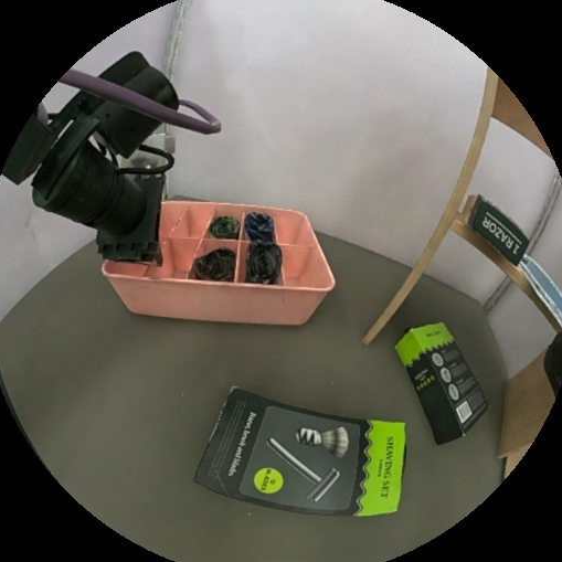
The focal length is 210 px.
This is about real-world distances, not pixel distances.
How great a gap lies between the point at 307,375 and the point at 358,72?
60.5 cm

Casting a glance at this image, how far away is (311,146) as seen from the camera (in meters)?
0.421

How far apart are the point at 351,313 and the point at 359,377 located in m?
0.120

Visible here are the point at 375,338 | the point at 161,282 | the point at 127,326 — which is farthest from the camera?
the point at 375,338

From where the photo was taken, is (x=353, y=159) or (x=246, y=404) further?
(x=353, y=159)

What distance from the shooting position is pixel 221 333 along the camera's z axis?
10.45 inches

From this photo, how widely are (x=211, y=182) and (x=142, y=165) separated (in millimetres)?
439

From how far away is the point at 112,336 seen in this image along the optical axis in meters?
0.216

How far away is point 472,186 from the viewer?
1.045 ft

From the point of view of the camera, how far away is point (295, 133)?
41.1 cm

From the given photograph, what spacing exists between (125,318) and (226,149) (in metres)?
0.493

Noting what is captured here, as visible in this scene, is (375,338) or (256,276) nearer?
(256,276)

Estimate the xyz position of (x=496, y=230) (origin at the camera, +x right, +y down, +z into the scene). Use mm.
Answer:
(167, -39, 93)

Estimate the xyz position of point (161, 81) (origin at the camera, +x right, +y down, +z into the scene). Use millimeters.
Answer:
(-80, -135, 75)

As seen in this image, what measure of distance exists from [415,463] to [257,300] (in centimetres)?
30.5

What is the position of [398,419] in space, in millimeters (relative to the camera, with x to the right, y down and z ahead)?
(156, 183, 200)

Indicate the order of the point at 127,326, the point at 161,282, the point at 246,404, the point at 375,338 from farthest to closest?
the point at 375,338 > the point at 127,326 > the point at 161,282 > the point at 246,404

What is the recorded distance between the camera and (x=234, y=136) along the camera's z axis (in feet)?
1.489

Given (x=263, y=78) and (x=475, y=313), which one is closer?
(x=263, y=78)

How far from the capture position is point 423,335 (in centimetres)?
25.5

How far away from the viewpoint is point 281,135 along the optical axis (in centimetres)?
42.4

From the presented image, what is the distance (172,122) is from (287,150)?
0.462 metres

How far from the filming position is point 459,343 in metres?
0.316
